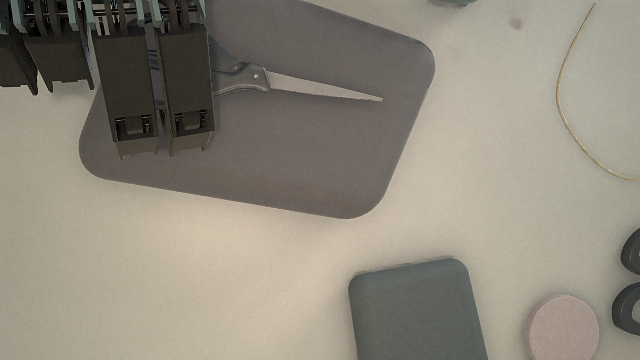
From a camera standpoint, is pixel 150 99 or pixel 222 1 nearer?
pixel 150 99

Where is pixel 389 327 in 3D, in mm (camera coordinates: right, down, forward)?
(53, 112, 385)

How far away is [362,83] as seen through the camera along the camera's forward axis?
35.4 cm

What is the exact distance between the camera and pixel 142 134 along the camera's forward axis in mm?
247

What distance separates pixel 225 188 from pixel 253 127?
0.150ft

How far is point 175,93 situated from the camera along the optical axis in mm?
230

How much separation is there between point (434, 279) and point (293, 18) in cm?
22.0

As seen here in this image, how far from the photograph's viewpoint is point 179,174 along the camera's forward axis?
1.104ft

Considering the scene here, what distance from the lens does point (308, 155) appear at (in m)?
0.347

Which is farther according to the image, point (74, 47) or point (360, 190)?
point (360, 190)

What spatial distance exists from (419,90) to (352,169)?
77 millimetres

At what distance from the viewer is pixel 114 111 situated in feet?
0.741

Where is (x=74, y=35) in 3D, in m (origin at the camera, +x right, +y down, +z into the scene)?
(-0.101, -0.059, 0.208)

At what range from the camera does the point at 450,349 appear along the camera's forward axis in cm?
39.4

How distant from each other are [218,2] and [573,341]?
393 mm

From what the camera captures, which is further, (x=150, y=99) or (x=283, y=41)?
(x=283, y=41)

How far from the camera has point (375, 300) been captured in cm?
38.3
